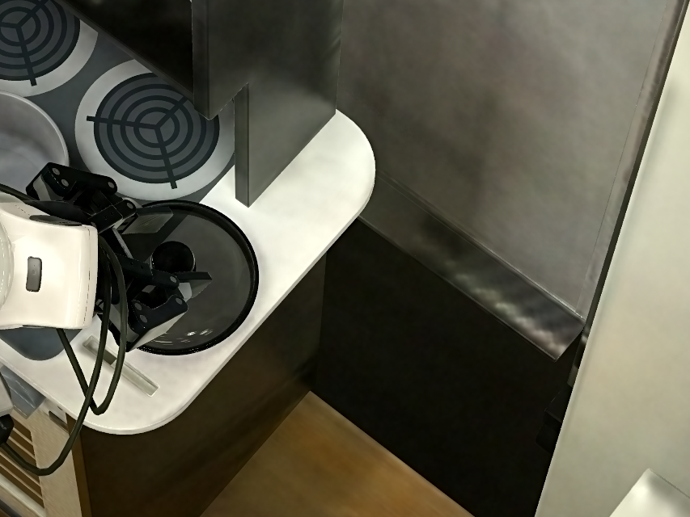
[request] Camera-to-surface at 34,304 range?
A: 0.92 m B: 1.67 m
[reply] B
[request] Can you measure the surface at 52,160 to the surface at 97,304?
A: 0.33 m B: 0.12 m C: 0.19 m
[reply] C
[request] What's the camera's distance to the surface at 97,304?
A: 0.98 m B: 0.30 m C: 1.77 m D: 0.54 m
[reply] C
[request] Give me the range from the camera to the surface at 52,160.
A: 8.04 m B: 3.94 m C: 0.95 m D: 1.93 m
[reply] D
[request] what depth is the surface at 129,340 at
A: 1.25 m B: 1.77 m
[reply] B
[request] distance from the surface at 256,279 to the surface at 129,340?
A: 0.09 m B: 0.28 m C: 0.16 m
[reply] C
